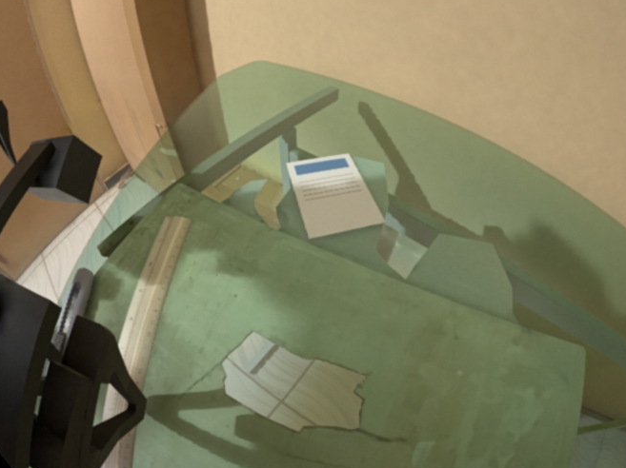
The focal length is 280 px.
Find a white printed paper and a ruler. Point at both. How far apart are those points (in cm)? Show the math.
White printed paper: pixel (325, 206), depth ~ 25.5 cm
Ruler: pixel (131, 340), depth ~ 15.8 cm
Difference across the image ~ 17.6 cm
Depth difference = 25.5 - 15.8 = 9.7 cm
Total distance = sqrt(difference across the image**2 + depth difference**2) = sqrt(17.6**2 + 9.7**2) = 20.1 cm
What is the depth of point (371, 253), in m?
0.227
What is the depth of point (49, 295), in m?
0.810
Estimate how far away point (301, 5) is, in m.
0.395
